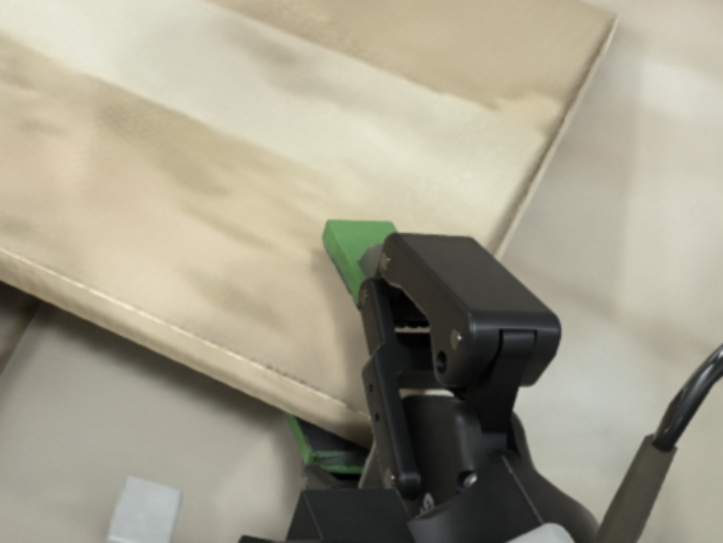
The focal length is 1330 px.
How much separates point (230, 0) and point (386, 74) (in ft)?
0.246

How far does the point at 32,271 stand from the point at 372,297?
0.423 ft

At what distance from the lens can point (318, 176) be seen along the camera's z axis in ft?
1.596

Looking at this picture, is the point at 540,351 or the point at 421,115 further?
the point at 421,115

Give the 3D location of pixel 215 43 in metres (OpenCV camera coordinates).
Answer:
(-0.059, -0.092, 0.528)

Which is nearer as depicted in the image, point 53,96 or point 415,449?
point 415,449

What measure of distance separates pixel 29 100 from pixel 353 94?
0.125m

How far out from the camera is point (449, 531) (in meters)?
0.321

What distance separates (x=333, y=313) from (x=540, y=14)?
19.5 cm

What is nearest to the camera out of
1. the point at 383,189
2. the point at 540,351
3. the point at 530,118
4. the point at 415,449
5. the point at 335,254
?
the point at 540,351

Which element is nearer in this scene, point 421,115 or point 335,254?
point 335,254

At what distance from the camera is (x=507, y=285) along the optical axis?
1.160ft

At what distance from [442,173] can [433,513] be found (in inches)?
7.69

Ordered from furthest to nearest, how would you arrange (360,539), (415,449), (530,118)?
(530,118) → (415,449) → (360,539)

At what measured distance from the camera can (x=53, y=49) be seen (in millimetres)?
513

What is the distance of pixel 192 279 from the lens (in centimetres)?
44.6

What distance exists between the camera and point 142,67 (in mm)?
513

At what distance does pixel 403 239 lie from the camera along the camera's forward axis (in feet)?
1.211

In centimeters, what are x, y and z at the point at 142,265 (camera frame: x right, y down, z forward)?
(-7.4, -0.2, 44.7)

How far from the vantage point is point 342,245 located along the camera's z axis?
413 millimetres

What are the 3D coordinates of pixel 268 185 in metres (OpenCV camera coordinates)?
(-0.034, -0.031, 0.480)

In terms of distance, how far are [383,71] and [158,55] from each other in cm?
9.0

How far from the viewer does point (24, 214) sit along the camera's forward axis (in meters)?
0.455
